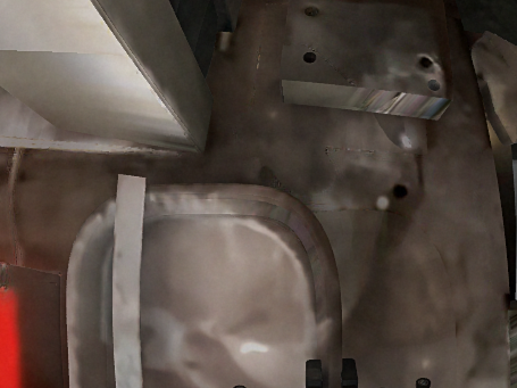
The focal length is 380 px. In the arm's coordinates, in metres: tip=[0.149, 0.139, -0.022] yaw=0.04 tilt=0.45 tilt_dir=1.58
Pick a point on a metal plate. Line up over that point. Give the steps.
Metal plate: at (361, 22)
Spot straight below the gripper: (326, 358)
Offset right in the picture ≈ 0.032 m
Offset up in the picture ≈ 0.215 m
Picture right, in the arm's axes = (cos(yaw), sin(yaw)) = (cos(0.04), sin(0.04)) = (0.999, 0.040)
Picture up, in the arm's axes = (-sin(yaw), cos(yaw)) = (-0.040, 0.999)
Move = offset right · picture right + offset up · picture up = 0.032 · (0.999, 0.040) + 0.215 · (-0.040, 0.999) = (0.023, 0.216) m
Target = tip + move = (0.149, 0.139) + (0.023, 0.216) = (0.172, 0.355) m
Distance to move = √(0.023² + 0.216²) = 0.217 m
Already lined up (within 0.02 m)? 0.217 ≥ 0.02, so no
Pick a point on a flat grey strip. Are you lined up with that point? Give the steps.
Flat grey strip: at (126, 250)
Spot straight below the gripper: (326, 358)
Offset right in the picture ≈ -0.104 m
Offset up in the picture ≈ 0.063 m
Picture right, in the arm's axes = (cos(yaw), sin(yaw)) = (cos(0.04), sin(0.04)) = (0.999, 0.040)
Picture up, in the arm's axes = (-sin(yaw), cos(yaw)) = (-0.040, 0.999)
Move = offset right · picture right + offset up · picture up = -0.104 · (0.999, 0.040) + 0.063 · (-0.040, 0.999) = (-0.106, 0.059) m
Target = tip + move = (0.149, 0.139) + (-0.106, 0.059) = (0.043, 0.198) m
Distance to move = √((-0.106)² + 0.059²) = 0.121 m
Lined up (within 0.02 m)? 0.121 ≥ 0.02, so no
